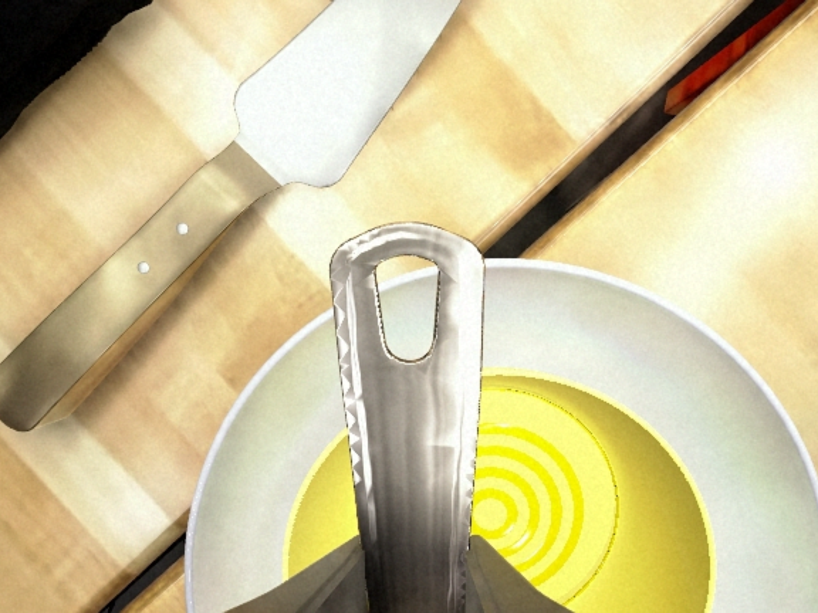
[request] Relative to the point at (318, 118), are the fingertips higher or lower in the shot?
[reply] Lower.
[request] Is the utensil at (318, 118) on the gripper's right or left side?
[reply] Left.
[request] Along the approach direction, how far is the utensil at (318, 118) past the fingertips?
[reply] 186 mm.
